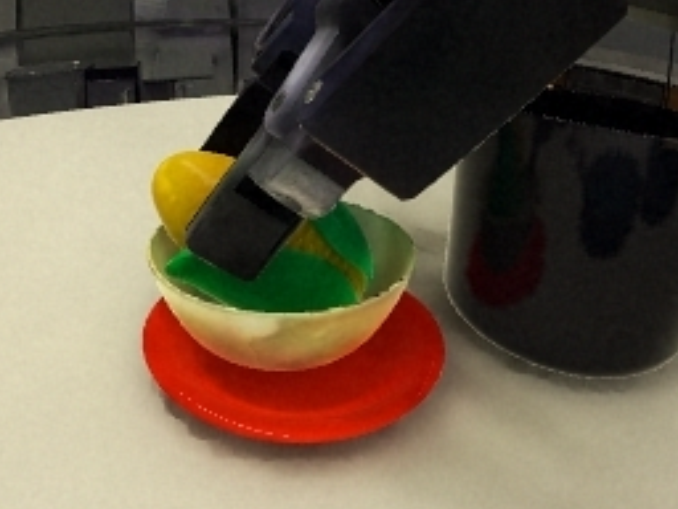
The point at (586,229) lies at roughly 0.12 m from the camera.
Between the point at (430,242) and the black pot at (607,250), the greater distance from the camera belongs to the point at (430,242).
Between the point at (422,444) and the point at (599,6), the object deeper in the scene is the point at (422,444).
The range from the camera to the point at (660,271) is 0.12 m.
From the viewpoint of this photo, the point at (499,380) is 0.15 m away.
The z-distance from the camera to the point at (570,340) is 0.13 m.
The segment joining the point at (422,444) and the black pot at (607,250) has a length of 0.07 m.
